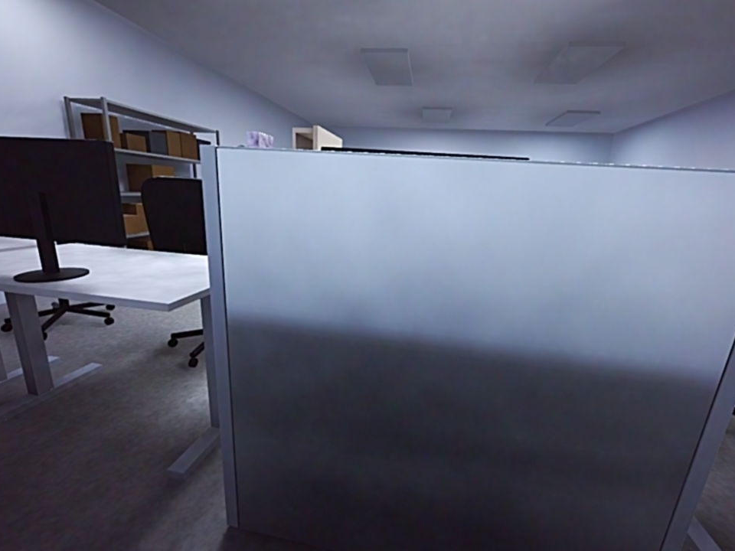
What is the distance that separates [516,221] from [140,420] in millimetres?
1829

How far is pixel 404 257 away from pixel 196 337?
2.212 meters

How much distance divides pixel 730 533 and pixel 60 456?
252.0cm

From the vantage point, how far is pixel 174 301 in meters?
1.064

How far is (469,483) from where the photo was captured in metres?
0.870

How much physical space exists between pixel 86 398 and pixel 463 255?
2.042 m

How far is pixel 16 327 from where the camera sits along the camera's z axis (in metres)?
1.624

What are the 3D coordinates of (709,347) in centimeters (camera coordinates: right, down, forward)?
(73.2, 15.4, 66.5)

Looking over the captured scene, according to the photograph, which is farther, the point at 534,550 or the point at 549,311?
the point at 534,550

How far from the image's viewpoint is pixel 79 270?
1.324 metres

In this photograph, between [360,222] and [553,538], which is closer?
[360,222]

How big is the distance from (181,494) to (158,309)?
0.707 metres

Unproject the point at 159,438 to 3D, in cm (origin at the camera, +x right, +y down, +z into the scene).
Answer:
(-90.3, 71.1, 148.9)

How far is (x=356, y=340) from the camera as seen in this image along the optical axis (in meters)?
0.841

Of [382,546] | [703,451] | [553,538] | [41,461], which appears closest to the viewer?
[703,451]

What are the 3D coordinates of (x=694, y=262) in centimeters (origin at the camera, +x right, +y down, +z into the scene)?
(66.7, -2.6, 63.5)

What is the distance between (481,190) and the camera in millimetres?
692

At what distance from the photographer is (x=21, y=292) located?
115.4 cm

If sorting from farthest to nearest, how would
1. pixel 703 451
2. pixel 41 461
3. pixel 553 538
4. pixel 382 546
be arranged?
pixel 41 461, pixel 382 546, pixel 553 538, pixel 703 451

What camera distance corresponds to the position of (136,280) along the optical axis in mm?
1261

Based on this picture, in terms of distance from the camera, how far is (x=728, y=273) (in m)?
0.626

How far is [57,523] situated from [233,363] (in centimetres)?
86.0

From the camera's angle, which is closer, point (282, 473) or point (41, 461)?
point (282, 473)
